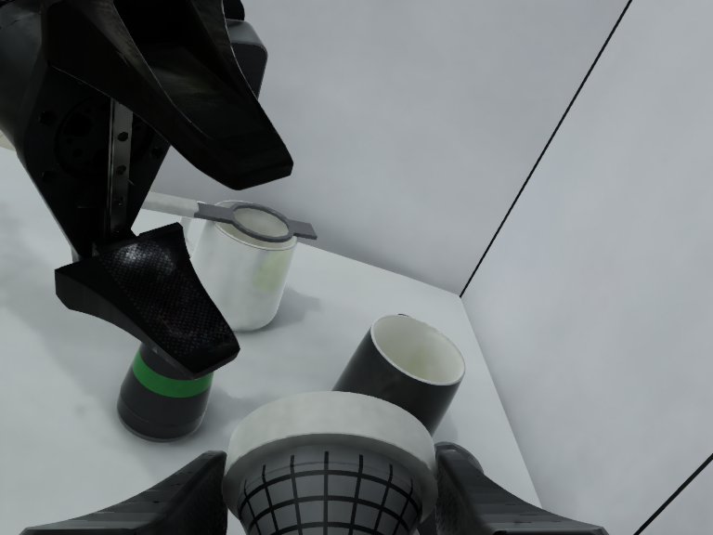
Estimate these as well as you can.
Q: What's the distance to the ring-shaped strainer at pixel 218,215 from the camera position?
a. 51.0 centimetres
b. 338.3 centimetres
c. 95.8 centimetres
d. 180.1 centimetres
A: a
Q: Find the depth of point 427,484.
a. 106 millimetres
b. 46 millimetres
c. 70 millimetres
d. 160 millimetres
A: d
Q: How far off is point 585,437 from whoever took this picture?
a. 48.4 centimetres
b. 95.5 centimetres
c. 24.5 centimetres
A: a
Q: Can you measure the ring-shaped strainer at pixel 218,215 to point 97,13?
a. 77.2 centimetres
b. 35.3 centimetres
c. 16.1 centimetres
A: b
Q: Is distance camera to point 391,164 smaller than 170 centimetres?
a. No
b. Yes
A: b
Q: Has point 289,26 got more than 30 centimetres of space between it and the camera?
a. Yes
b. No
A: a
